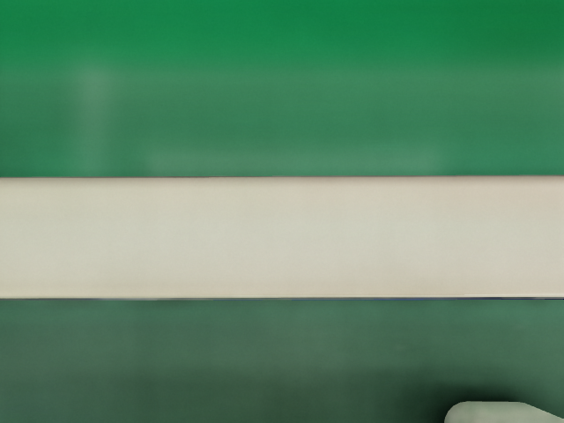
**How far does the camera sit from the point at (409, 9)?**
around 193 mm

**What's the range from the camera to the point at (346, 69)?**
around 190 mm

**Tell me the distance between the camera and the point at (433, 387).**
around 174 mm

**the depth at the point at (463, 185)?**
around 179 mm

**At what distance from the camera does the point at (412, 328) appear?**
around 176 mm

**the point at (547, 307) further than 260 mm from cam
Answer yes or no.**
no

**Estimate how far from the lens the point at (294, 20) is.**
around 193 mm

